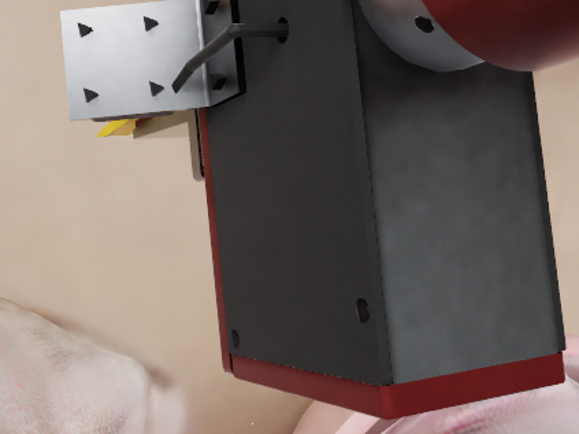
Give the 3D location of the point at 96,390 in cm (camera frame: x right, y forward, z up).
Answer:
(-11.5, 49.6, -10.4)

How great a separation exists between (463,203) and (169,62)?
82 mm

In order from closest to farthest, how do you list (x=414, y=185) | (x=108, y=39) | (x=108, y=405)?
(x=414, y=185) < (x=108, y=39) < (x=108, y=405)

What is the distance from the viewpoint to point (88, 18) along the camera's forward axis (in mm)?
199

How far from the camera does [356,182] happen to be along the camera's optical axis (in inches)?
5.87

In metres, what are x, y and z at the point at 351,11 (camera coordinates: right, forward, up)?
(0.011, 0.149, 0.037)

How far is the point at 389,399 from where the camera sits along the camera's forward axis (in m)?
0.148

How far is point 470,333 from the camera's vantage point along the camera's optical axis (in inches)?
6.16

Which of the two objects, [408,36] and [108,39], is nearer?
[408,36]

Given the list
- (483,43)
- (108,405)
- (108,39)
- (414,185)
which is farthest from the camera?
(108,405)

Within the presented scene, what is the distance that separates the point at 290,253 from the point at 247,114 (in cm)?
3.5

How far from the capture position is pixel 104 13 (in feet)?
0.652

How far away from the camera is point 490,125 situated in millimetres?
162

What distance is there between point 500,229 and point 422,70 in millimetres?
34

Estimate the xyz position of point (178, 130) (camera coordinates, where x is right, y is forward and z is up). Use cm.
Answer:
(-3.7, 27.2, 2.8)

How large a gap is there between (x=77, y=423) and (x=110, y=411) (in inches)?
1.66

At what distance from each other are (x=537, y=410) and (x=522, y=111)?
336mm

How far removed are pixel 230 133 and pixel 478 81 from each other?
0.061 metres

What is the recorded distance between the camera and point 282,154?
173 mm

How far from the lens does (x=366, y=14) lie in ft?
0.492

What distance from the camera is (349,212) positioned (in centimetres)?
15.2
